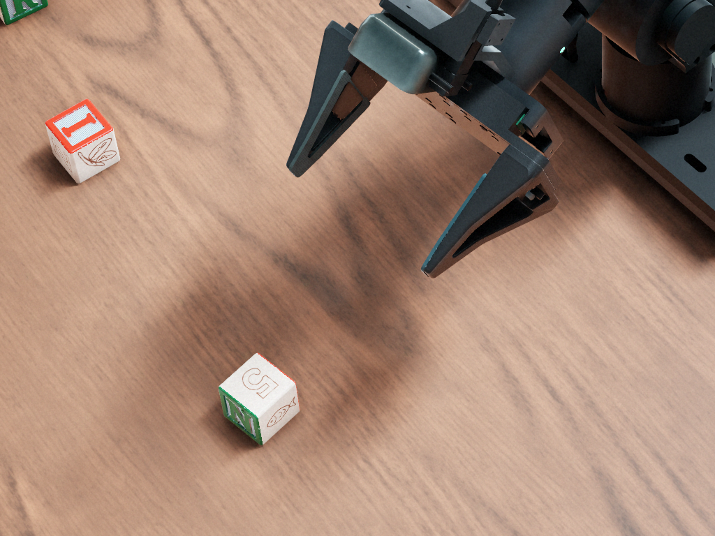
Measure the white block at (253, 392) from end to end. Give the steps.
True size ≈ 4.1 cm
Endpoints: (235, 372), (284, 425)
Size in pixels = √((284 − 235)² + (425 − 372)²) = 72 px
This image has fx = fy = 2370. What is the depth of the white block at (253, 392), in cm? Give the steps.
Distance = focal length × true size ÷ size in pixels = 2370 × 4.1 ÷ 72 = 135.0 cm
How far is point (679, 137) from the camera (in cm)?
135.2
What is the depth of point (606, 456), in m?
1.274
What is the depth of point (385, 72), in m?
1.133
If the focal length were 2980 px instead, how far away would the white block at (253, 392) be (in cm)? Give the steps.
Distance = focal length × true size ÷ size in pixels = 2980 × 4.1 ÷ 72 = 169.7 cm
